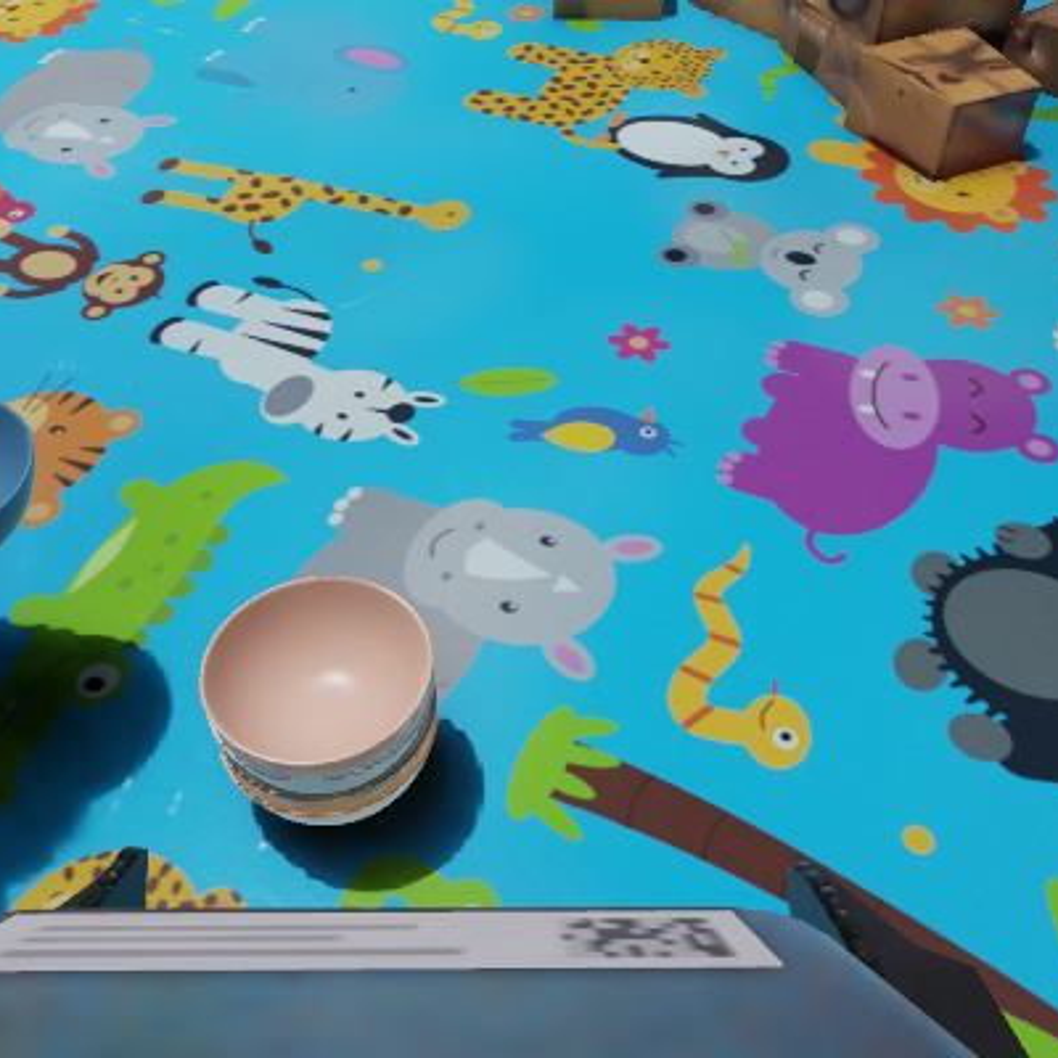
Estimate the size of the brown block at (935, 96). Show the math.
Physical span ~ 11.9 cm
Edge pixels: (860, 51), (1020, 147)
Span in the image = sqrt((1020 - 860)**2 + (147 - 51)**2) = 187 px
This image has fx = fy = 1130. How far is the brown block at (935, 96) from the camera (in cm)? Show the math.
Distance from the camera = focal length * physical span / span in the image = 1130 * 11.9 / 187 = 71.9 cm
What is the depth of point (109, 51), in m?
0.852
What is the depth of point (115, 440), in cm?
56.0
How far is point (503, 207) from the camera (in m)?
0.702
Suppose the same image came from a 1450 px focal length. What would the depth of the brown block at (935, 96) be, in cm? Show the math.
Distance from the camera = focal length * physical span / span in the image = 1450 * 11.9 / 187 = 92.3 cm
